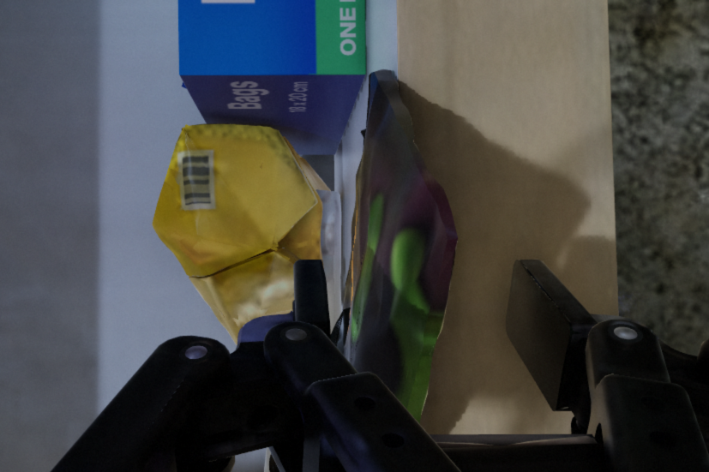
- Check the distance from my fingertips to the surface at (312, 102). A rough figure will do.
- roughly 18 centimeters
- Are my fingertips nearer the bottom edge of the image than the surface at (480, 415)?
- no
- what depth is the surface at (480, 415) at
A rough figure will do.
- roughly 20 centimeters
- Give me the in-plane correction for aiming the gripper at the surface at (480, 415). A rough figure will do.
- right: 3 centimeters, then down: 5 centimeters
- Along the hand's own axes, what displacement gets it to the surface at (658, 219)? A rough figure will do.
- right: 24 centimeters, then down: 9 centimeters, then forward: 30 centimeters
